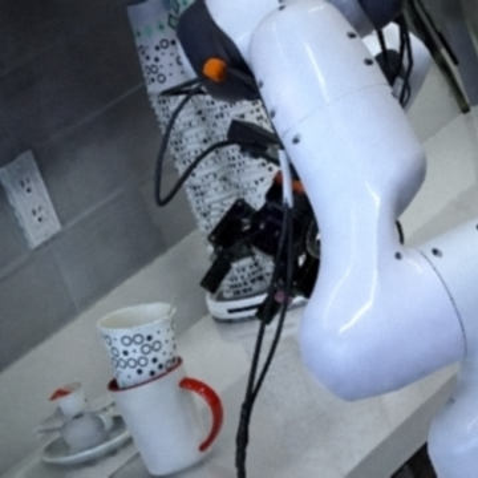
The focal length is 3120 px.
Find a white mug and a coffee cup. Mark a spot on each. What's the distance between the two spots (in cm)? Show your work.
White mug: pixel (146, 409), depth ≈ 345.4 cm
Coffee cup: pixel (144, 331), depth ≈ 343.6 cm
Gap in the image plane ≈ 8.7 cm
Depth gap = 345.4 - 343.6 = 1.8 cm
Straight-line distance = sqrt(gap in the image plane^2 + depth gap^2) = sqrt(8.7^2 + 1.8^2) = 8.9 cm
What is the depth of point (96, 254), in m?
3.97
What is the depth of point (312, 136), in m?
2.76
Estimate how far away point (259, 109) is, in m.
3.96
